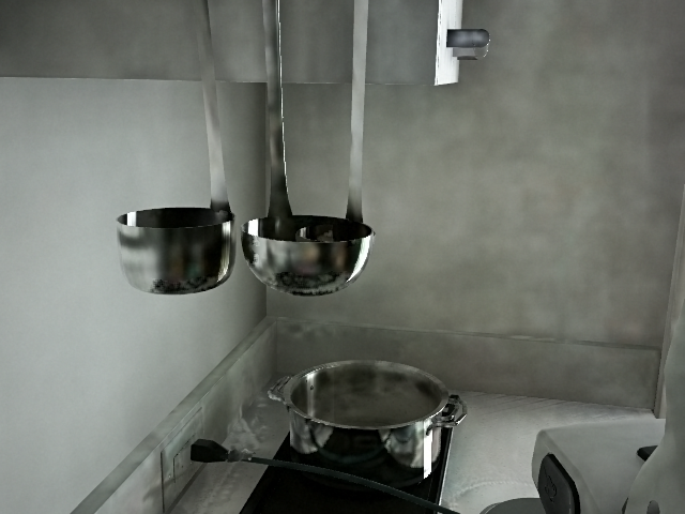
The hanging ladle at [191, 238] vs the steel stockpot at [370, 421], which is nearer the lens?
hanging ladle

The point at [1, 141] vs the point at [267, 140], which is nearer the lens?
point at [1, 141]

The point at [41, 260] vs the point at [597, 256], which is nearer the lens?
point at [41, 260]

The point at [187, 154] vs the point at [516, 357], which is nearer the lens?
point at [187, 154]

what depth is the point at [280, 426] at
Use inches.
42.5

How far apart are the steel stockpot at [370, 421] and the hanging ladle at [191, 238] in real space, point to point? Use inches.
27.3

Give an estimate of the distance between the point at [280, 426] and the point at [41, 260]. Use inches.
21.9

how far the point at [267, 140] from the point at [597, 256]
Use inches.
22.4

